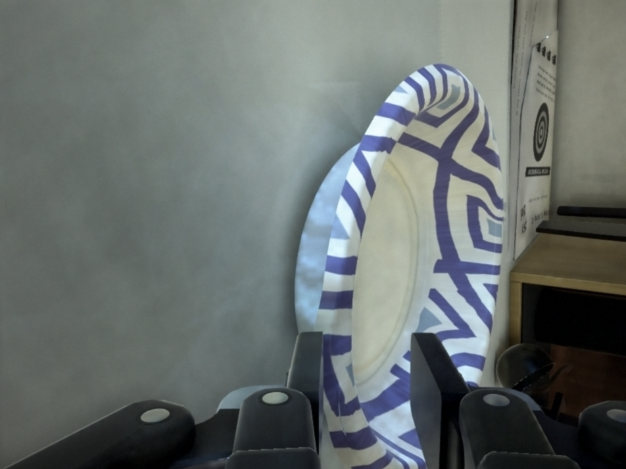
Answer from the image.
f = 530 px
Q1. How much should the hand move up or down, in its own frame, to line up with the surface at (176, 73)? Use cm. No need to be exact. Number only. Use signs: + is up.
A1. 7

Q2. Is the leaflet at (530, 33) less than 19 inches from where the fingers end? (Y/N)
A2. Y.

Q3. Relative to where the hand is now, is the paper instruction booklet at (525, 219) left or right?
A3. right

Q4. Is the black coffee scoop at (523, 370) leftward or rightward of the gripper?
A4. right

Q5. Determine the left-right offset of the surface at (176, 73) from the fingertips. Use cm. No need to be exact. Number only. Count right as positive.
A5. -5

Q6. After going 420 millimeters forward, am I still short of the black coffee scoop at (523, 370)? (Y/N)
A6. N.

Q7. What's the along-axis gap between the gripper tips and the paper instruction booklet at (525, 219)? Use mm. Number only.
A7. 290

